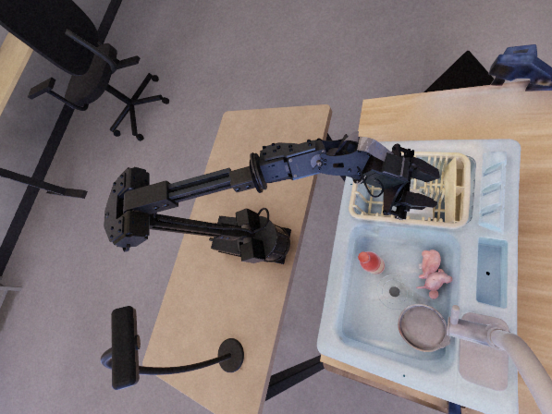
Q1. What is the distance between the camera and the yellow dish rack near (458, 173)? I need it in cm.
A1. 49

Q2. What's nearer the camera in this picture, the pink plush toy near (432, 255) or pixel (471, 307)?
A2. pixel (471, 307)

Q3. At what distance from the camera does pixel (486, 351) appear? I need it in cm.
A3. 37

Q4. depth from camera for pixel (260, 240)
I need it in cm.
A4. 61

